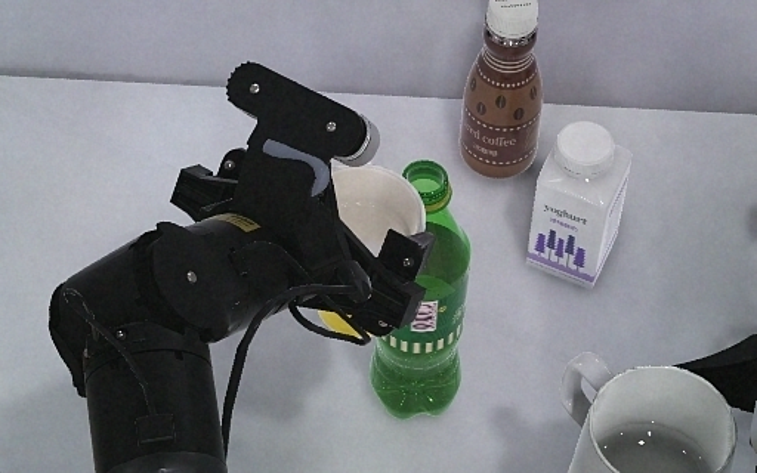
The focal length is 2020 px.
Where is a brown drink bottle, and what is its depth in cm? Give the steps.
Pixel: (515, 89)
Endpoints: (466, 84), (542, 92)
Size in the image = √((542 - 466)² + (92 - 84)²) = 76 px
Real size ≈ 5.4 cm
Distance from the camera = focal length · real size / size in the image = 2020 · 5.4 / 76 = 143.5 cm
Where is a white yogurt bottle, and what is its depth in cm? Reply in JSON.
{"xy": [562, 192], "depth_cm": 136.3}
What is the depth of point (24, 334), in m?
1.405
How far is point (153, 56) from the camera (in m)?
1.537
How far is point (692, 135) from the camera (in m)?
1.520
